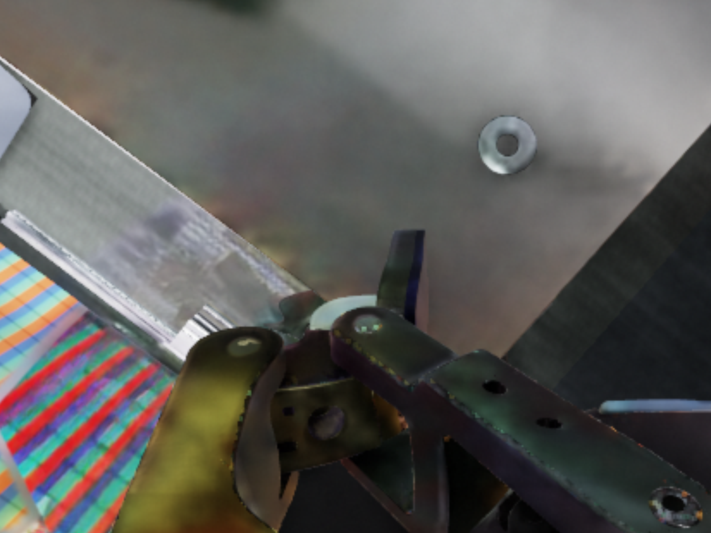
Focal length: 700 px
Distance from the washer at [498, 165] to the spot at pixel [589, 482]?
15.5 cm
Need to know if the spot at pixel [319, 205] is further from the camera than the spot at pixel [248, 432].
yes
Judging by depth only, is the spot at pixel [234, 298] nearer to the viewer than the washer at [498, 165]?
no
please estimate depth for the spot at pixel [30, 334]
93.6 cm
